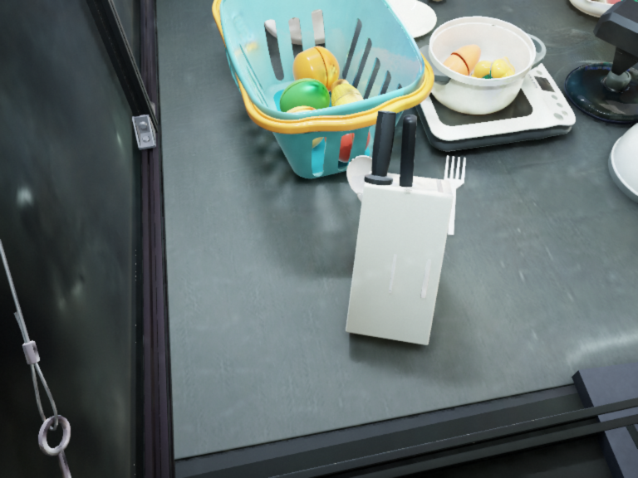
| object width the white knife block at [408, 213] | 7 centimeters |
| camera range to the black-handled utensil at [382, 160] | 43 centimeters |
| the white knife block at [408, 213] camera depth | 43 centimeters |
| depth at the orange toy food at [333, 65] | 66 centimeters |
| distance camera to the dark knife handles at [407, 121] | 41 centimeters |
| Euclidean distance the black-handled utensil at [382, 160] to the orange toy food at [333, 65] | 28 centimeters |
